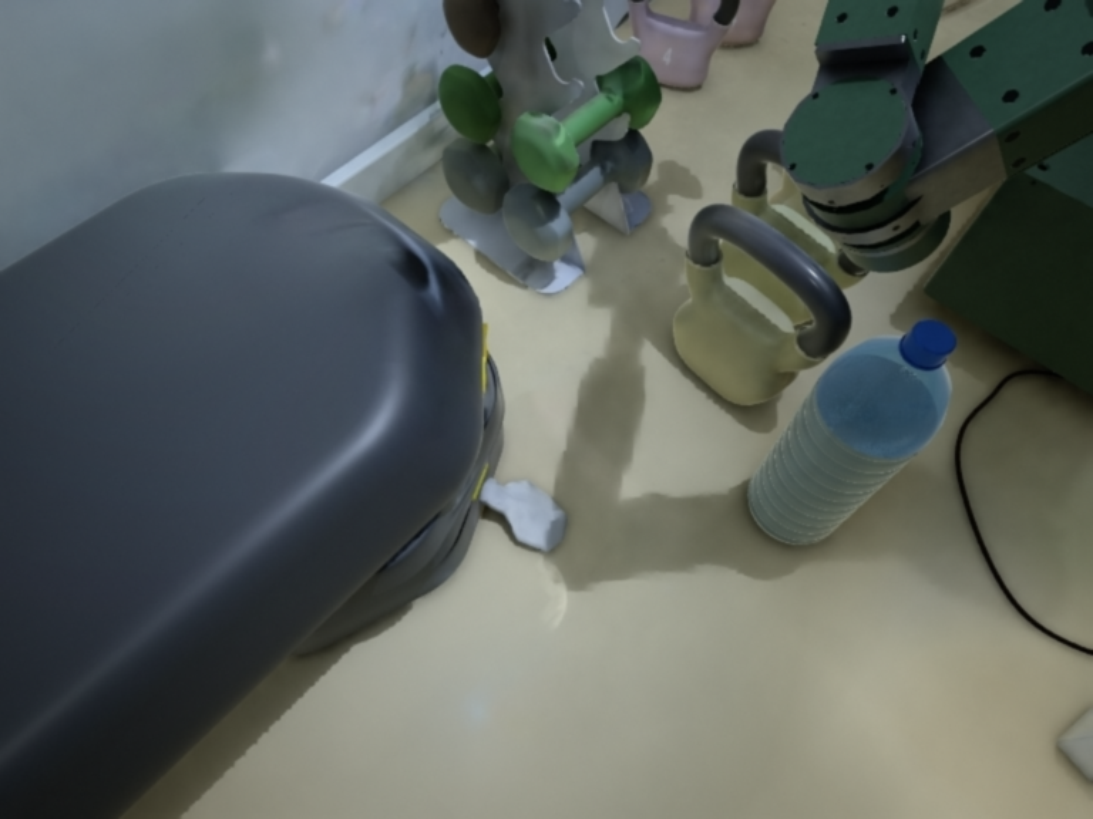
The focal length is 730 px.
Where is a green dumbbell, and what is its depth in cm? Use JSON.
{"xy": [557, 155], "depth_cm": 74.2}
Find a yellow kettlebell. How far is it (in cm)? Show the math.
Position in the image: (742, 368)
Endpoints: (687, 248), (808, 369)
Apparent size = √((808 - 687)² + (369 - 248)²) = 171 px
True size ≈ 17.6 cm
Depth = focal length × true size / apparent size = 730 × 17.6 / 171 = 75.1 cm
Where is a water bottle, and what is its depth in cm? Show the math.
Position in the image: (830, 434)
Endpoints: (814, 386), (898, 470)
Apparent size = √((898 - 814)² + (470 - 386)²) = 119 px
True size ≈ 9.4 cm
Depth = focal length × true size / apparent size = 730 × 9.4 / 119 = 57.7 cm
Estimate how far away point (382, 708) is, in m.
0.672
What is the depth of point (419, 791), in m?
0.640
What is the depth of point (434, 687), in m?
0.682
